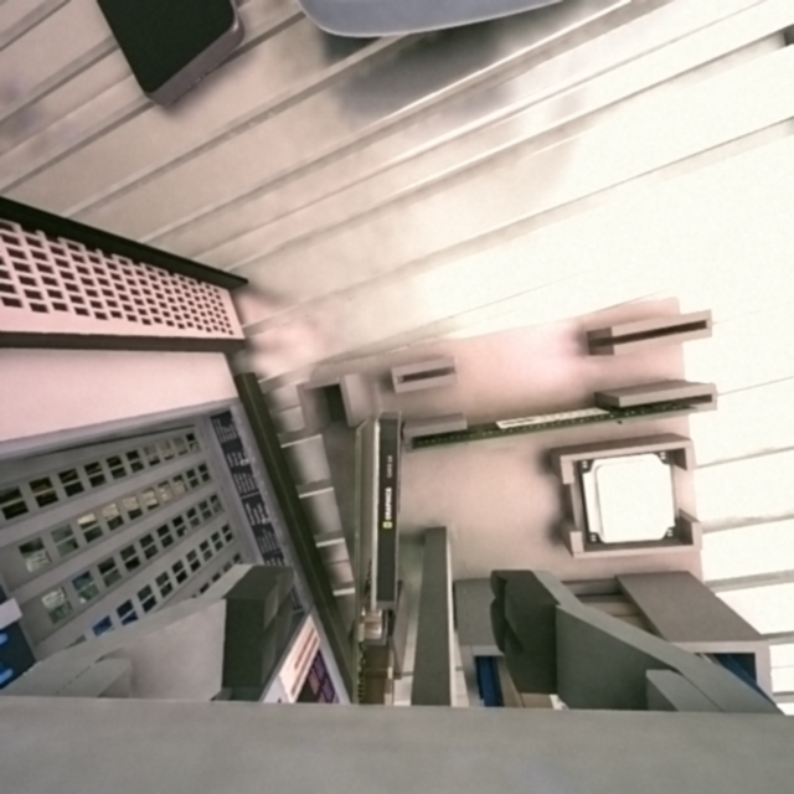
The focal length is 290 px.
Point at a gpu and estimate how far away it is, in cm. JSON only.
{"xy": [376, 665], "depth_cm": 15.2}
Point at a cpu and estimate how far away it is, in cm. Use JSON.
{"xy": [617, 484], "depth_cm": 15.9}
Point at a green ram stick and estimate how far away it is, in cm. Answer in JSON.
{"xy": [524, 423], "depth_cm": 15.4}
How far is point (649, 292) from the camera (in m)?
0.16
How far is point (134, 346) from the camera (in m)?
0.13
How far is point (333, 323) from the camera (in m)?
0.19
